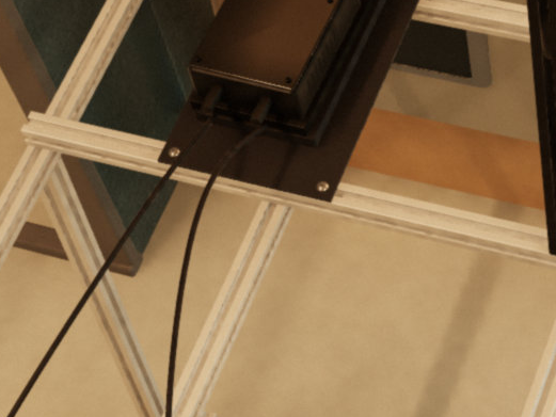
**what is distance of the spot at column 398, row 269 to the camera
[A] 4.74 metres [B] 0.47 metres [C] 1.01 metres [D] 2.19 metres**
[D]

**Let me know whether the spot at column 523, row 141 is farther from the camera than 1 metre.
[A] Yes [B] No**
[A]

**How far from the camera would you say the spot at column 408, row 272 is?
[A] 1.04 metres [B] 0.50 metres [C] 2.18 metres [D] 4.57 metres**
[C]

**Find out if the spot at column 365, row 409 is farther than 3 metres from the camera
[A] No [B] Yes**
[A]

